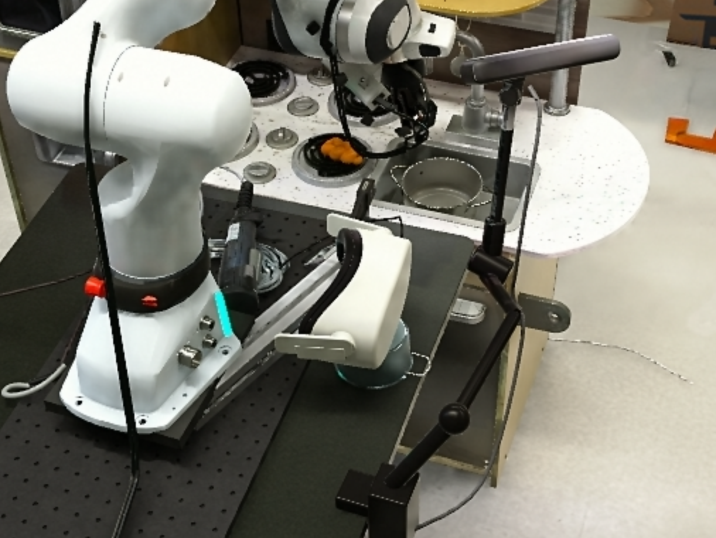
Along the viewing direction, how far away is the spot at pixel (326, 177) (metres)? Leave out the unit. 2.02
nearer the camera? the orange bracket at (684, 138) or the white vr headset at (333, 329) white vr headset
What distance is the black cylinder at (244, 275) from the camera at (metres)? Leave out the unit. 1.58
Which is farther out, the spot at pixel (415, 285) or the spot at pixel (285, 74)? spot at pixel (285, 74)
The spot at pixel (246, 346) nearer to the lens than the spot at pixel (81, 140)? No
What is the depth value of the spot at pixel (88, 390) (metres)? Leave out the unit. 1.42
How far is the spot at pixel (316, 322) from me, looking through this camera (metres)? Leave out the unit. 1.41
